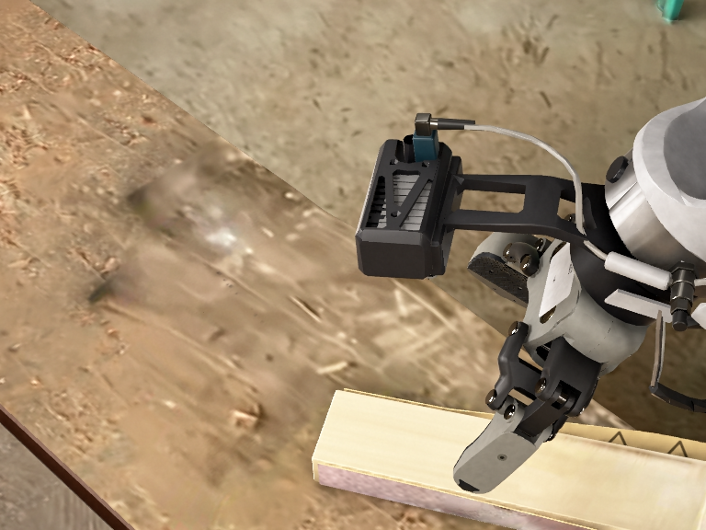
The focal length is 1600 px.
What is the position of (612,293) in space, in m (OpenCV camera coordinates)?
(0.113, 0.012, 0.697)

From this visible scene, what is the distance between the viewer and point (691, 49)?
2.181 metres

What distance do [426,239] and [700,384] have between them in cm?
120.4

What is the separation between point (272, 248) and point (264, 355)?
87mm

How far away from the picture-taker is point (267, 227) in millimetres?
1019

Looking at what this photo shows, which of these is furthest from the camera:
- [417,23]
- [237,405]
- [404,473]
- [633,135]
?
[417,23]

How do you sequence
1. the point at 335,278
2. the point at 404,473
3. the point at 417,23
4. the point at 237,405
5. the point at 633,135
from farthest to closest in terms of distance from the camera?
the point at 417,23
the point at 633,135
the point at 335,278
the point at 237,405
the point at 404,473

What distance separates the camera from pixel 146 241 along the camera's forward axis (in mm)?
1012

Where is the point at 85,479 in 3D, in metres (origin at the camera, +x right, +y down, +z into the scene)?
(-0.150, 0.120, 0.894)

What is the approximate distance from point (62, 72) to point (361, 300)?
301 millimetres

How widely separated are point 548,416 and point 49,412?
33.4cm

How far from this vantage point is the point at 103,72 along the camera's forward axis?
3.671ft

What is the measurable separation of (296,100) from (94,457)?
4.259 ft

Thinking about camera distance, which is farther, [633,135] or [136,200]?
[633,135]

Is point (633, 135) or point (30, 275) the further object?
point (633, 135)

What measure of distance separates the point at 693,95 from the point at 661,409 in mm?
518

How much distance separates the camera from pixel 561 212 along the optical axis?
6.578 feet

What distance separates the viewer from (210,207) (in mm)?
1030

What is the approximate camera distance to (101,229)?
40.15 inches

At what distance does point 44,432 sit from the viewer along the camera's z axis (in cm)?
91.7

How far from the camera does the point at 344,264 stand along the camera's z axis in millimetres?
991

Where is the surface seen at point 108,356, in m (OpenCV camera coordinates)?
(-0.146, 0.055, 0.952)

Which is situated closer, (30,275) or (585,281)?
(585,281)
